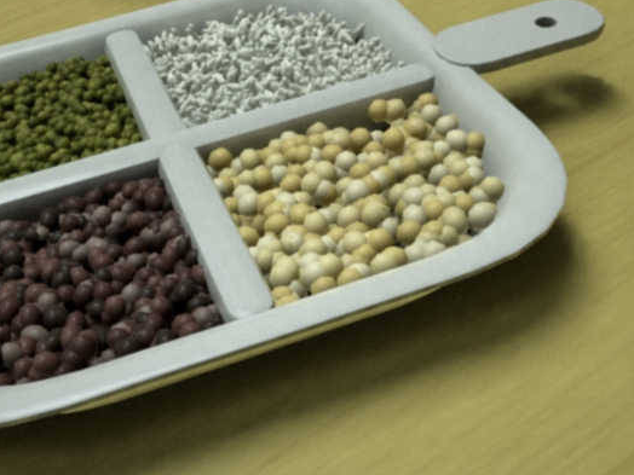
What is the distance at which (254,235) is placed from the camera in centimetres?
21.2

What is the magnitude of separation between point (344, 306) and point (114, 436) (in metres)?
0.058

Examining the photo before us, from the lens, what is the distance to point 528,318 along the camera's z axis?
0.692 feet

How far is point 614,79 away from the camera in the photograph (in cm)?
28.4

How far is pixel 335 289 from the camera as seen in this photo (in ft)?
0.632

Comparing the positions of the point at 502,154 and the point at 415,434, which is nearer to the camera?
the point at 415,434

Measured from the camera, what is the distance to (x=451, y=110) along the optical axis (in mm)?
246

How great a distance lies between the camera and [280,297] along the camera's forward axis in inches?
7.70

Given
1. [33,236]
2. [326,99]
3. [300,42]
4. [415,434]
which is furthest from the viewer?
[300,42]

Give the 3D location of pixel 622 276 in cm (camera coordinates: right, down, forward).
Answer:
(7.4, 0.9, 21.8)

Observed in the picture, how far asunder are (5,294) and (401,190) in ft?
0.312

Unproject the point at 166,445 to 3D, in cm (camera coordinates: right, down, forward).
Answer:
(-3.2, 4.4, 19.3)

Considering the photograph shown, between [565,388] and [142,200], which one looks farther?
[142,200]

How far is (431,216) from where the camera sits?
21.4cm

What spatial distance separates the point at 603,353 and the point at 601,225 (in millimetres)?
44

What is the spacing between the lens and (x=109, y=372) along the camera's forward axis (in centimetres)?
17.8

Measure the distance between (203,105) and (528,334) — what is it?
113 millimetres

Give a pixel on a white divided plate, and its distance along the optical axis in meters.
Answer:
[511,33], 0.262 meters
